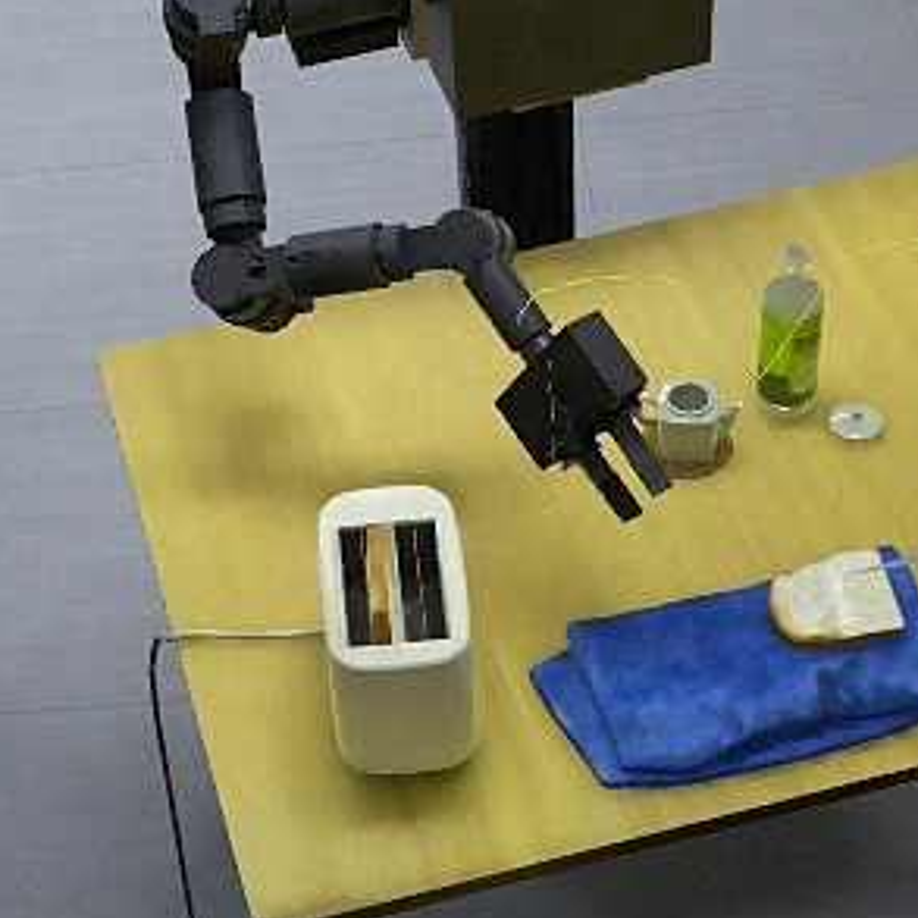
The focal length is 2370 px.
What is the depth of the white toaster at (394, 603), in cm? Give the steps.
True size ≈ 27.0 cm
Edge pixels: (383, 489), (411, 770)
Size in pixels = √((411 - 383)² + (770 - 489)²) = 282 px
Distance = focal length × true size / size in pixels = 2370 × 27.0 / 282 = 226.9 cm
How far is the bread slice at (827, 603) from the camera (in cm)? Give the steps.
True size ≈ 12.1 cm
Edge pixels: (771, 618), (892, 588)
Size in pixels = √((892 - 771)² + (618 - 588)²) = 125 px
Distance = focal length × true size / size in pixels = 2370 × 12.1 / 125 = 229.4 cm
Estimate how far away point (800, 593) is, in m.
2.30
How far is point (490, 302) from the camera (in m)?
2.26
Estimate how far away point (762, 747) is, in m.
2.23
